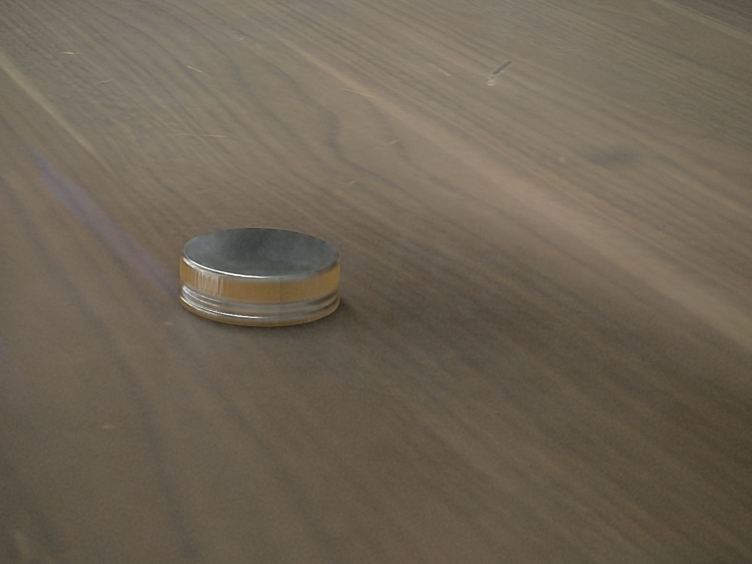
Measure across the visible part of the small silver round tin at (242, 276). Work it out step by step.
Real size ≈ 3.8 cm
Edge pixels: (180, 276), (339, 278)
Apparent size = sqrt((339 - 180)^2 + (278 - 276)^2) = 159 px
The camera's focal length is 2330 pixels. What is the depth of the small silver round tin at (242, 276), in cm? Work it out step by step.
Depth = focal length * real size / apparent size = 2330 * 3.8 / 159 = 55.7 cm
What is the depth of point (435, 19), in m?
0.887
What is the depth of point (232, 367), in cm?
53.0
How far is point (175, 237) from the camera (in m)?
0.618
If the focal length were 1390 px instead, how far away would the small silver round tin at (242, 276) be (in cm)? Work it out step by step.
Depth = focal length * real size / apparent size = 1390 * 3.8 / 159 = 33.2 cm
